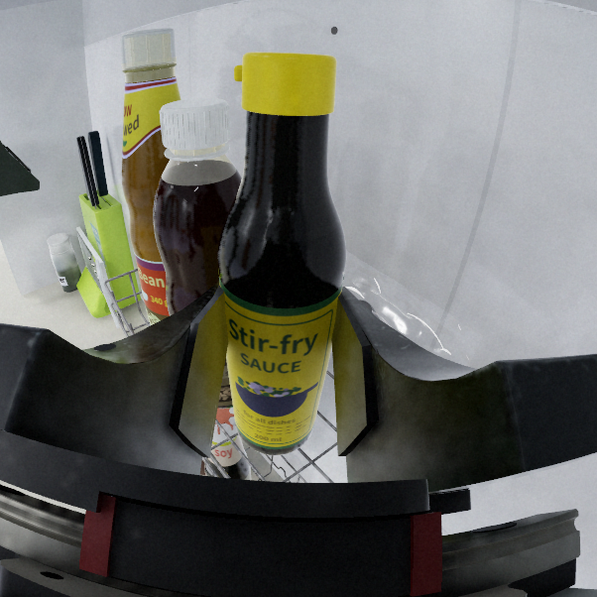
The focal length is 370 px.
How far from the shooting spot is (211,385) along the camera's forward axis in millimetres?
116

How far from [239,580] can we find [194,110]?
149 mm

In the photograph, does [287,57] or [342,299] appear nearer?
[287,57]

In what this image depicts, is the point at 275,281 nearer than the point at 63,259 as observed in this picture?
Yes

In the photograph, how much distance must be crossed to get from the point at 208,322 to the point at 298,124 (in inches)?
2.41

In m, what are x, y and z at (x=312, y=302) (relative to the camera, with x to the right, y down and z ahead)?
(0.005, 0.001, 0.120)

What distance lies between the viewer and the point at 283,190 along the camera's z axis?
0.103m

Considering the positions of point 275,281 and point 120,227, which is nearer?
point 275,281

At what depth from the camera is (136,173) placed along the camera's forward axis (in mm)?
191

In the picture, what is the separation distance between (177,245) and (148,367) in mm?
104

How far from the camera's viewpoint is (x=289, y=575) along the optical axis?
25mm

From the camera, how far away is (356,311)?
0.372 ft

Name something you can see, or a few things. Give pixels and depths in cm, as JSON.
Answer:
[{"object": "grey wire rack", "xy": [230, 437], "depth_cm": 22.3}, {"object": "stir-fry sauce bottle", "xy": [272, 312], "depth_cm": 11.9}, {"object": "black handled knife", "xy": [85, 156], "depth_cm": 51.2}, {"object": "pepper shaker", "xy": [68, 257], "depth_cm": 65.5}]

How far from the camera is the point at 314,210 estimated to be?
0.356ft

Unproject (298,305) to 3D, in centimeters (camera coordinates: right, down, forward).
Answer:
(0.0, 0.2, 11.9)

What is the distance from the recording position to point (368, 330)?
98 millimetres

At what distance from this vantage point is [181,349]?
0.289 feet

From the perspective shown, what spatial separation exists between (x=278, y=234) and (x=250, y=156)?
25 mm
